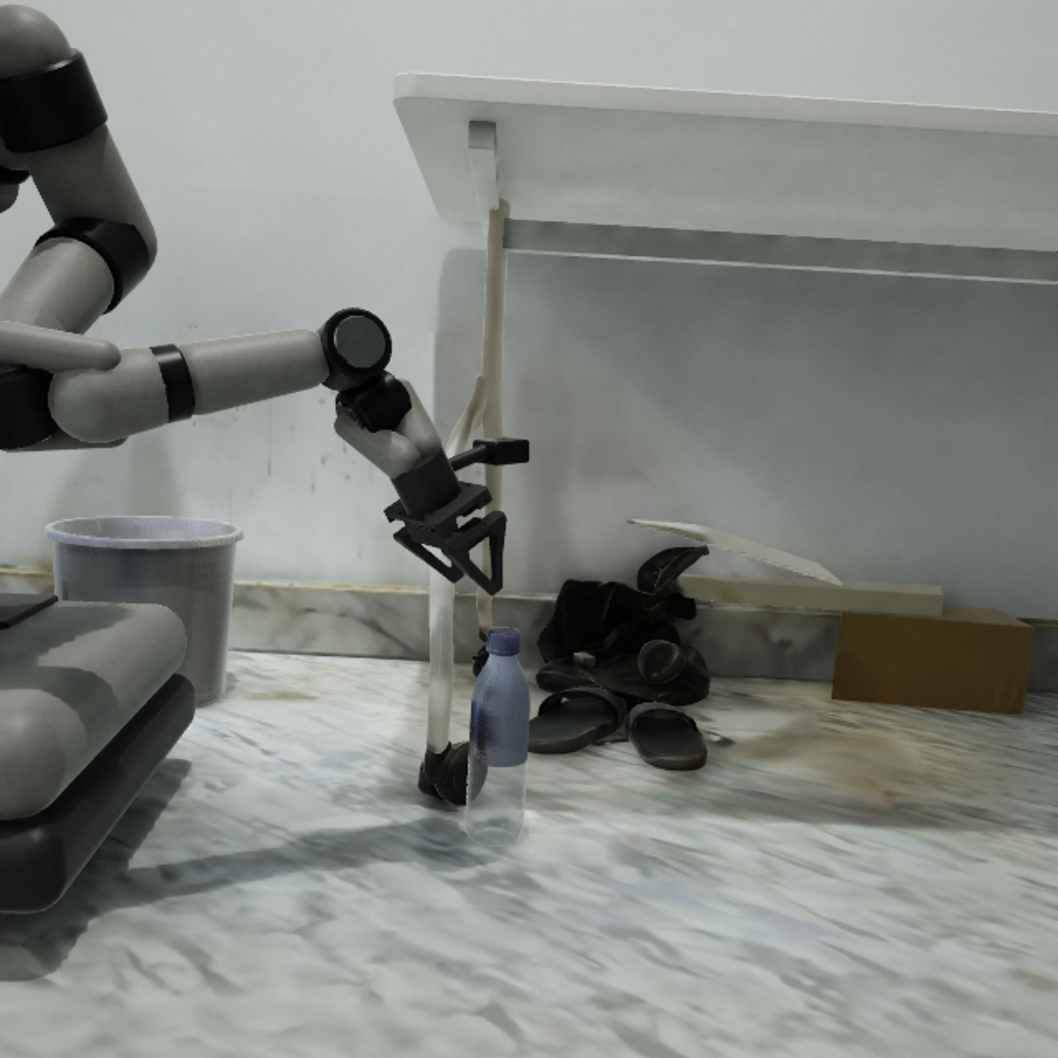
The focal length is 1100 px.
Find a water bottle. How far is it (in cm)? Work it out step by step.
Location: (496, 680)
Opposite edges: (492, 846), (503, 656)
Apparent size = sqrt((503 - 492)^2 + (846 - 656)^2) = 190 px
Real size: about 19.2 cm
Depth = focal length * real size / apparent size = 1100 * 19.2 / 190 = 111.2 cm
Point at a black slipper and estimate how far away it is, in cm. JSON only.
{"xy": [551, 731], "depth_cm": 146.2}
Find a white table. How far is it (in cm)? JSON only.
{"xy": [804, 181], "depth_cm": 131.5}
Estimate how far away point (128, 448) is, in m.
1.835
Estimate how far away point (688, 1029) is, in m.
0.809
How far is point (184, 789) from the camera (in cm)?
122.2
